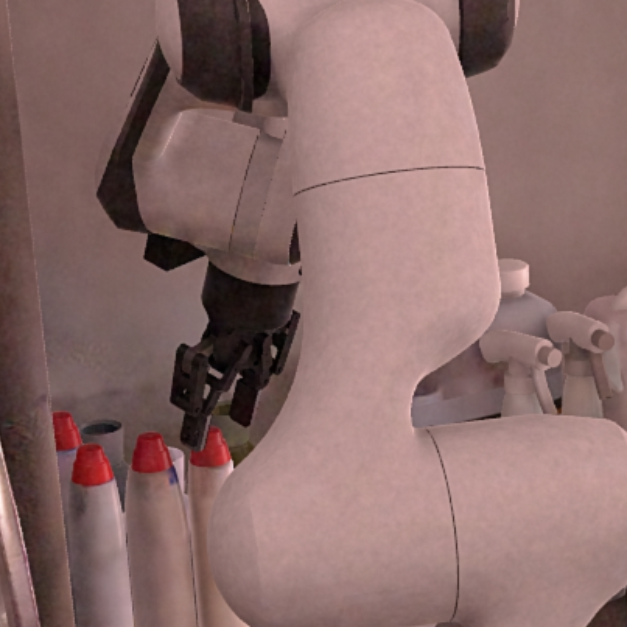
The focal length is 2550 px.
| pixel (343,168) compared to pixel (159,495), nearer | Pixel (343,168). |
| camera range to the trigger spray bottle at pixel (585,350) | 2.34 m. |
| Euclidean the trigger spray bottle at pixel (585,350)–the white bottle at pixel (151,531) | 0.47 m. |
